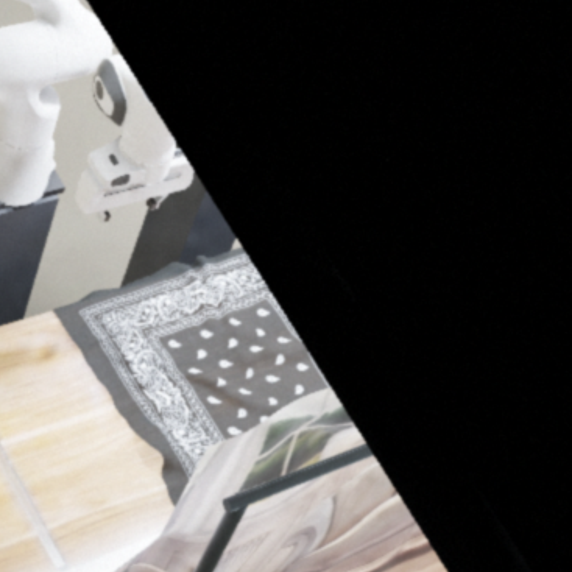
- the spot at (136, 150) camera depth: 2.87 metres
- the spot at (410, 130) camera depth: 1.47 metres
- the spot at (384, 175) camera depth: 1.43 metres
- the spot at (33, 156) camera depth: 3.29 metres
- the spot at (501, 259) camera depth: 1.41 metres
